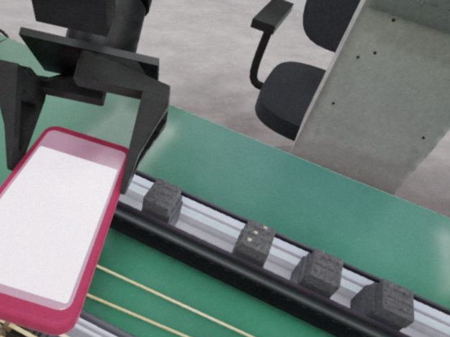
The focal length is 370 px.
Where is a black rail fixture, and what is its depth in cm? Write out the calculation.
Location: (282, 260)
Opposite edges: (275, 307), (303, 244)
Apparent size = sqrt((303 - 275)**2 + (307 - 244)**2) = 69 px
True size ~ 7.0 cm
Depth = focal length * true size / apparent size = 370 * 7.0 / 69 = 37.5 cm
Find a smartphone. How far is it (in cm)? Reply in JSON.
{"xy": [50, 275], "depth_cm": 21.5}
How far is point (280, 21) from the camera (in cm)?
112.4
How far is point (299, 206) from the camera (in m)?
0.485
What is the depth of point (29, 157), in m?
0.292
